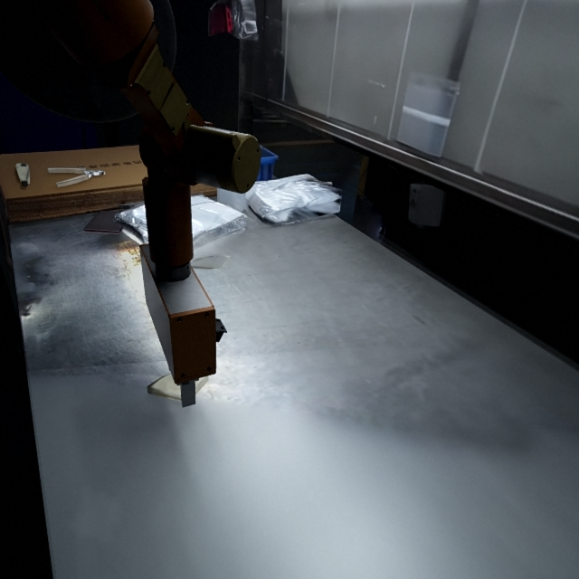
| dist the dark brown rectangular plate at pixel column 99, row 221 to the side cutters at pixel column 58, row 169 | 205 mm |
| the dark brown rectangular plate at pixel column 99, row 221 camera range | 950 mm |
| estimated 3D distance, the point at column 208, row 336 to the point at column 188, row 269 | 77 mm |
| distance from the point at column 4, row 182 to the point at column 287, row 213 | 619 mm |
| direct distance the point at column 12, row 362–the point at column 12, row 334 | 75 mm |
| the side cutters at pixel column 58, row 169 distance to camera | 1031 mm |
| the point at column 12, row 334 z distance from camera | 1074 mm |
